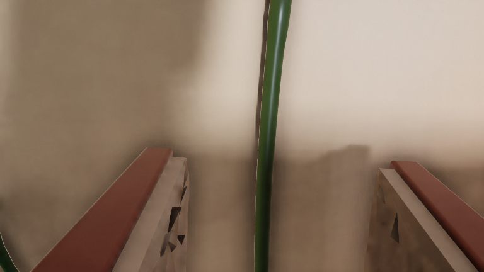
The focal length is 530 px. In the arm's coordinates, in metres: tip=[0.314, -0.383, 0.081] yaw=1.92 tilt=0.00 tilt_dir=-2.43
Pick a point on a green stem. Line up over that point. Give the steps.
Green stem: pixel (278, 17)
Going straight down, the gripper lands at: (272, 199)
Offset right in the picture ≈ -0.001 m
Offset up in the picture ≈ 0.029 m
Picture right, in the arm's axes = (cos(yaw), sin(yaw)) = (cos(1.92), sin(1.92)) = (-0.342, 0.940)
Picture up, in the arm's axes = (-sin(yaw), cos(yaw)) = (-0.940, -0.342)
Move = offset right × picture right + offset up × picture up = -0.001 × (-0.342, 0.940) + 0.029 × (-0.940, -0.342) = (-0.027, -0.011) m
Goal = tip + move = (0.314, -0.383) + (-0.027, -0.011) = (0.287, -0.394) m
Length of the move = √((-0.027)² + (-0.011)²) = 0.029 m
Already lined up (within 0.02 m)? 0.029 ≥ 0.02, so no
